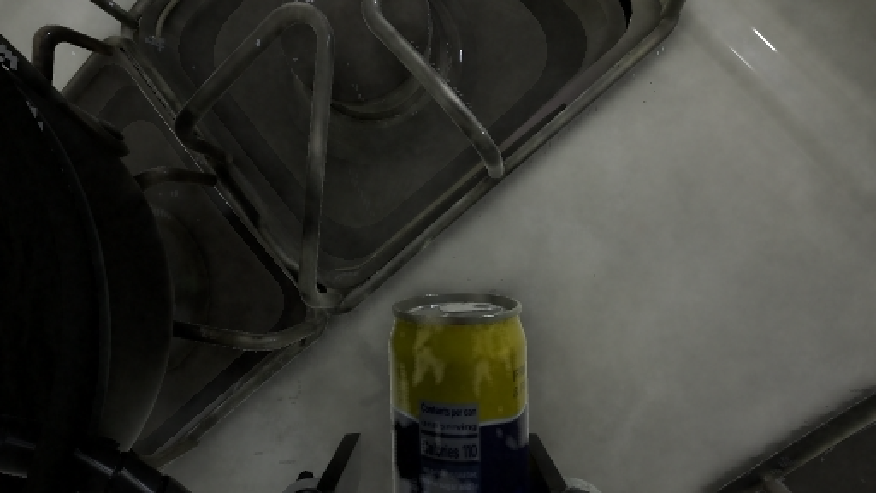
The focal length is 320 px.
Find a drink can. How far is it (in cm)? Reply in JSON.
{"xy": [481, 420], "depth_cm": 10.7}
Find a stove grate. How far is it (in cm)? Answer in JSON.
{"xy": [209, 96], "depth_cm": 14.2}
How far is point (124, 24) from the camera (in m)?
0.185
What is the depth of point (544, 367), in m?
0.158
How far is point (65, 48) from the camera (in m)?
0.201
